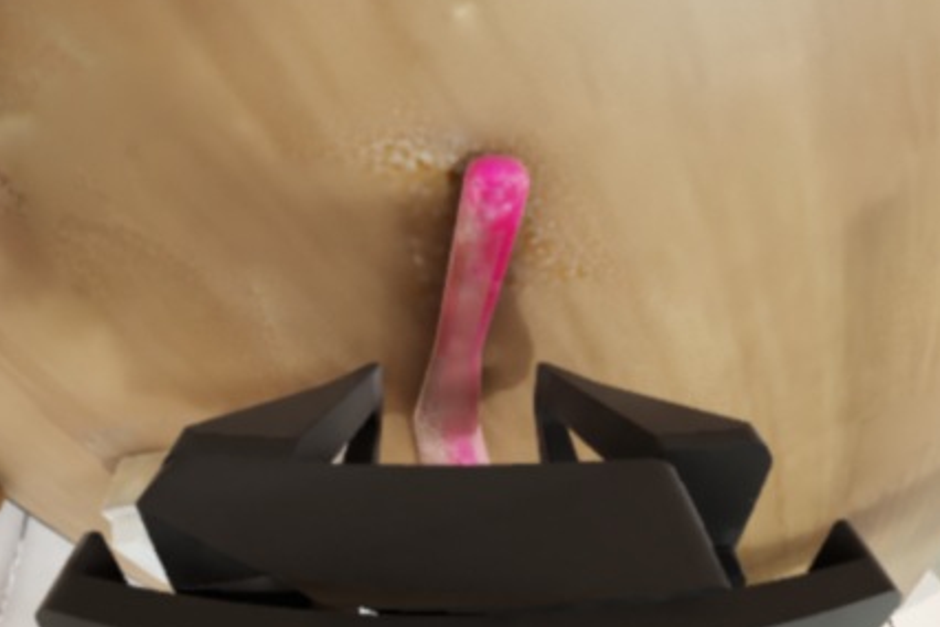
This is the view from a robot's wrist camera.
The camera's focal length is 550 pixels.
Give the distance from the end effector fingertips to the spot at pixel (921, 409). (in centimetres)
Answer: approximately 21.4 cm
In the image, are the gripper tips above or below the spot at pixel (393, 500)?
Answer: above
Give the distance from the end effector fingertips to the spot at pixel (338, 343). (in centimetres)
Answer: approximately 3.5 cm
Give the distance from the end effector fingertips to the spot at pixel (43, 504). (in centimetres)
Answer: approximately 24.1 cm
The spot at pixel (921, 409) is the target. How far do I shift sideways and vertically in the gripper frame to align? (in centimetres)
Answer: 21.1 cm to the right and 3.3 cm down
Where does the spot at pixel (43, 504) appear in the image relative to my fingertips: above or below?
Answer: below
